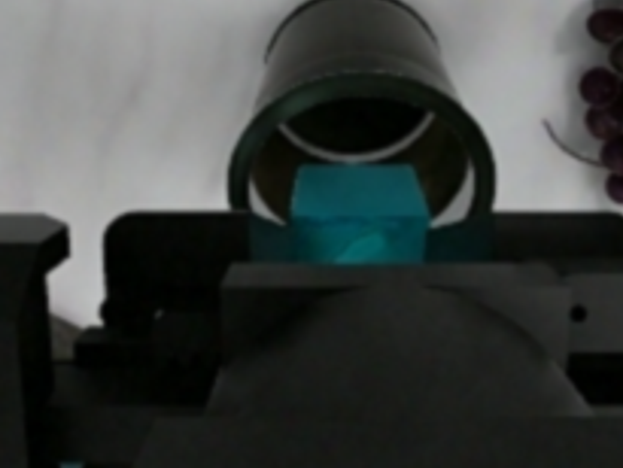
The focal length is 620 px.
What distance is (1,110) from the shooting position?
303mm

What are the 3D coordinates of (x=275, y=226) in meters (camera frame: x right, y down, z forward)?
(-0.008, -0.003, 0.143)

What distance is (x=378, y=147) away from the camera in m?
0.304

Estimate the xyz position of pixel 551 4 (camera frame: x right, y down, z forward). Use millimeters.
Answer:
(108, -104, 259)

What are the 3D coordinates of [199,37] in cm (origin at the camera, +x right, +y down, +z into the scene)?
(-5.0, -9.2, 27.5)

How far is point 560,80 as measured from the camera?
0.283 metres

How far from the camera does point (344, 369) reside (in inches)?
2.62

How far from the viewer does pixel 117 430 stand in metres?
0.105

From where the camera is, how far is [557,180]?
1.048 feet

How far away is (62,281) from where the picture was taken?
375 millimetres

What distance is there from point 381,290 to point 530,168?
25.7cm

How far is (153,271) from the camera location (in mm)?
125

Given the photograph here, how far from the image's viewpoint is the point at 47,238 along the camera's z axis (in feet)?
0.335
